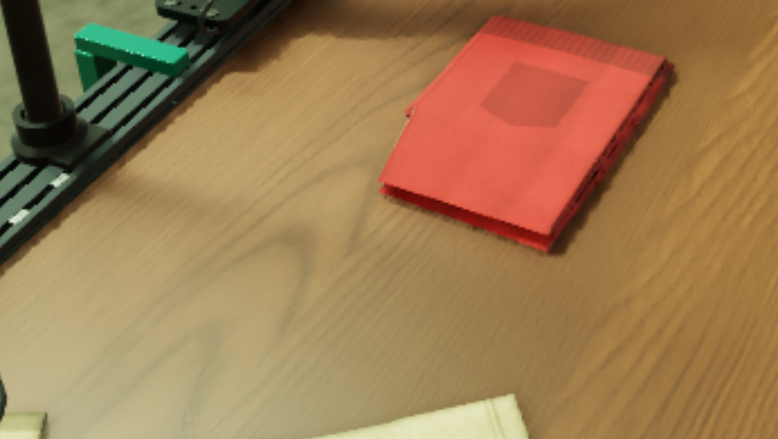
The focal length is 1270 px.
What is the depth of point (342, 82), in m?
1.026
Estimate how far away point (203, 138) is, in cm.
96.1
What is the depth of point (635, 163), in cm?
95.0
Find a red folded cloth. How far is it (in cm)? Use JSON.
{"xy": [475, 127], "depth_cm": 95.1}
